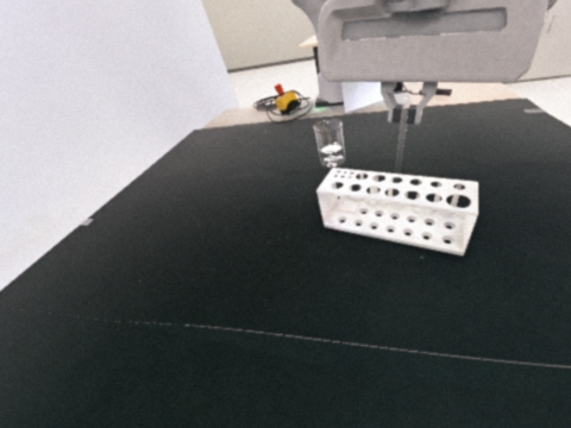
Estimate the distance between the camera and the white test tube rack near 356,203. (in mm) Use a full sentence.
The distance between the lens and the white test tube rack near 356,203 is 445mm.
What is the range offset of the point at 195,148 behind the point at 2,299 (mm)? Use a full sentence.
The depth offset of the point at 195,148 relative to the point at 2,299 is 382mm.
Please give distance of the clear glass beaker near 333,139 from the emergency stop box near 282,102. (in mm) Use a full sentence.
The vector from the clear glass beaker near 333,139 to the emergency stop box near 282,102 has a length of 468mm.
Does the emergency stop box near 282,102 lie farther from the camera than the clear glass beaker near 333,139? Write 1 for yes and 0 for no.
1
Would you say the point at 124,202 lies more than 1000mm from where the camera is? Write 1 for yes and 0 for no.
0
Distance from the white test tube rack near 356,203 to the point at 124,202 (mm)? Use a full sentence.
The actual distance between the point at 124,202 and the white test tube rack near 356,203 is close to 621mm.
